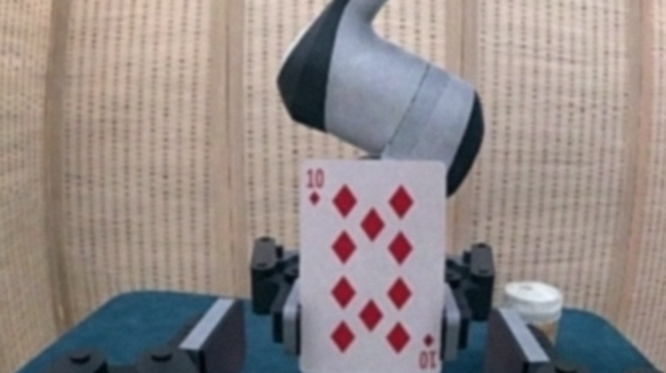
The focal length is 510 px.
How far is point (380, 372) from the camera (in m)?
0.198
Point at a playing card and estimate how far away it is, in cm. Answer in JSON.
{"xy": [367, 251], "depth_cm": 20.0}
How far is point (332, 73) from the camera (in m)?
0.395
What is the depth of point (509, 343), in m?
0.123
